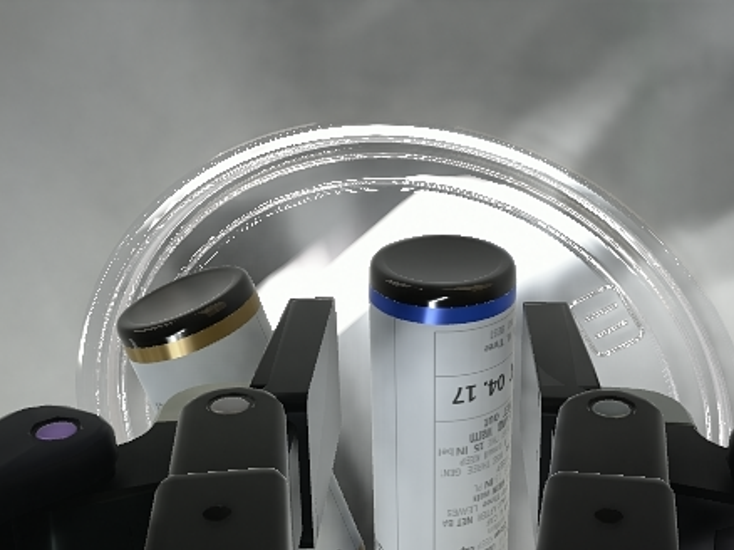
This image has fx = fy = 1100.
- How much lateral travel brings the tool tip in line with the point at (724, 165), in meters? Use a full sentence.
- Seen from the wrist camera, the point at (724, 165) is offset from the fingertips by 0.047m to the right.
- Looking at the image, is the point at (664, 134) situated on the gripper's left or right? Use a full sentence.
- The side of the gripper that the point at (664, 134) is on is the right.
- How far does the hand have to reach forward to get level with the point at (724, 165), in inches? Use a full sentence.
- Ignoring sideways offset, the point at (724, 165) is ahead of the fingertips along the tool axis by 0.6in.
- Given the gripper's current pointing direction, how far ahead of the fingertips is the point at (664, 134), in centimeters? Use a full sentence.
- For the fingertips to be even with the point at (664, 134), the arm must advance 1.6cm.
